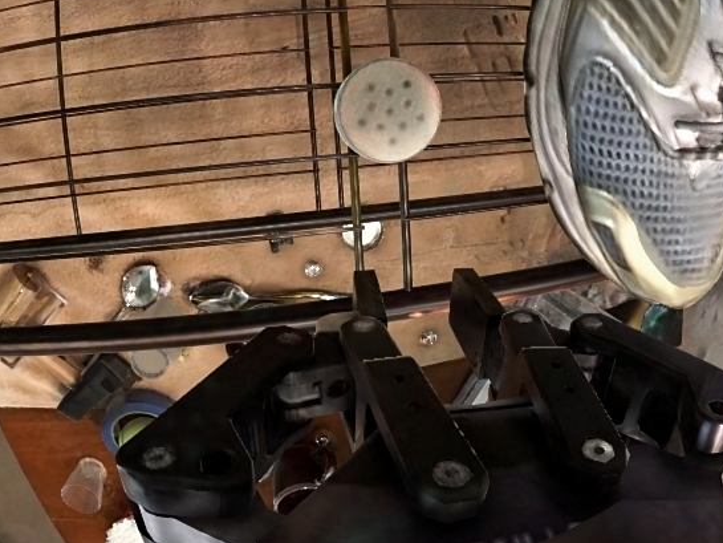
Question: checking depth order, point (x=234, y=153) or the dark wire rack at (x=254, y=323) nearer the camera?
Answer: The dark wire rack at (x=254, y=323)

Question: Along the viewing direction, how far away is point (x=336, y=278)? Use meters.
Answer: Approximately 0.553 meters

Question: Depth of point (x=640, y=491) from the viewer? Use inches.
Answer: Approximately 2.8 inches

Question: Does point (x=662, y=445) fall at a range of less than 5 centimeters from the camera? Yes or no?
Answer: No

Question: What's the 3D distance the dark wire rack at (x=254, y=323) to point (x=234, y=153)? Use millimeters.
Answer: Approximately 321 millimeters

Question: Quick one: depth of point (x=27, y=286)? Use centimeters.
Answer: Approximately 44.8 centimeters

